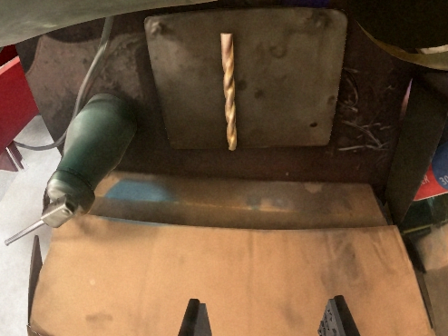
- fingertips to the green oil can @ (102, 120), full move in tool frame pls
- 154mm to the left, 53mm up, 155mm forward.
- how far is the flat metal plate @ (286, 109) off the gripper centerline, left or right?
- 29mm to the right.
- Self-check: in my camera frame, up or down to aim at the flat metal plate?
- Up.
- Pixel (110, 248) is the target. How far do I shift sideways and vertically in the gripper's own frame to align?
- 139mm to the left, 57mm down.
